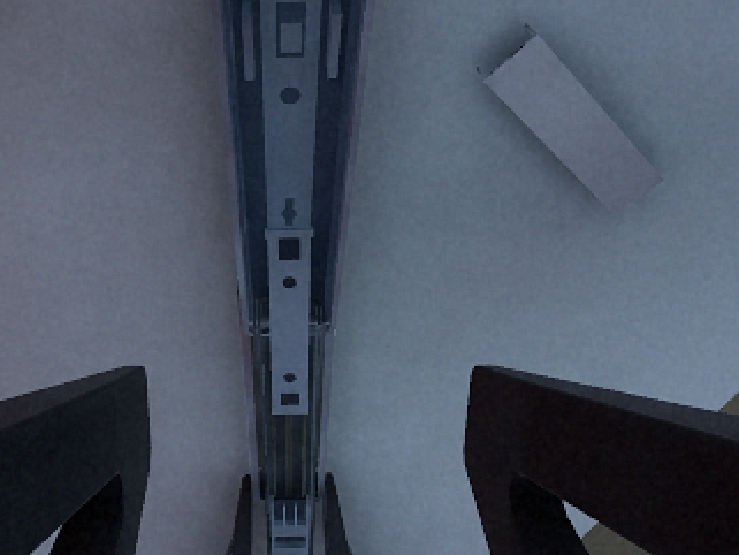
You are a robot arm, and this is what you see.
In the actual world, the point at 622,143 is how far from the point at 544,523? 0.099 m
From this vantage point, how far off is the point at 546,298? 0.183 m
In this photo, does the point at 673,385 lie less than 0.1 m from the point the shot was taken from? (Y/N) N
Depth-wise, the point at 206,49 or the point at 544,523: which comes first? the point at 544,523
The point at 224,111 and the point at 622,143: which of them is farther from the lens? the point at 622,143
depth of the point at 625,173 0.149 m
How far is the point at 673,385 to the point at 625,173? 0.098 m
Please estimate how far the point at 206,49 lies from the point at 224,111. 0.036 m
